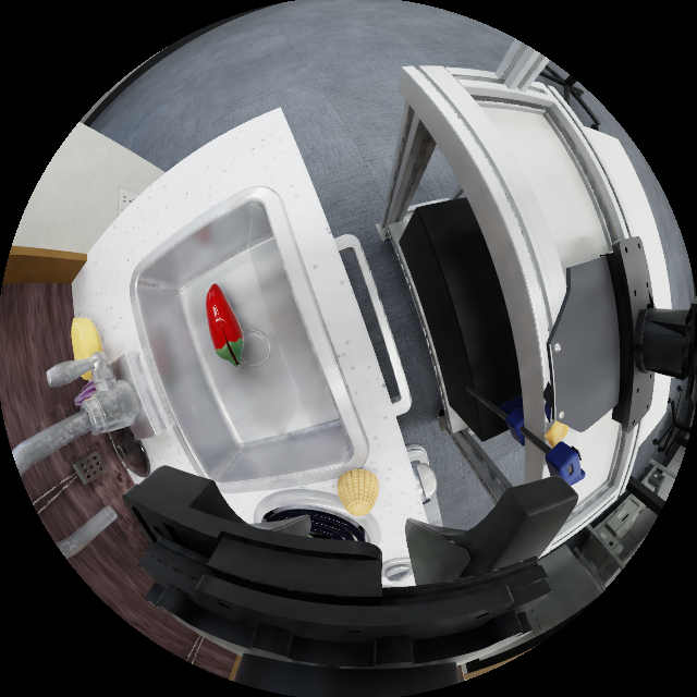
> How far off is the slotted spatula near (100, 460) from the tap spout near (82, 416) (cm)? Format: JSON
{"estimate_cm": 13.0}
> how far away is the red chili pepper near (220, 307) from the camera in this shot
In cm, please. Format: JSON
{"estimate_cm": 21.0}
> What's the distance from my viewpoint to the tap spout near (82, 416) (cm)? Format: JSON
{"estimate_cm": 10.8}
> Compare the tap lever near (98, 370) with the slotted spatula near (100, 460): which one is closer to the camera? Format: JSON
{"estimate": "tap lever"}
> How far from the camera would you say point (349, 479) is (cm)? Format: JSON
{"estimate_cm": 16.7}
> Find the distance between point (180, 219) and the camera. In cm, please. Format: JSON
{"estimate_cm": 16.0}
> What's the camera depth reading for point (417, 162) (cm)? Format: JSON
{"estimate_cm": 27.6}
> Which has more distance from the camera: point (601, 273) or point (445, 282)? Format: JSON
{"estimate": "point (445, 282)"}
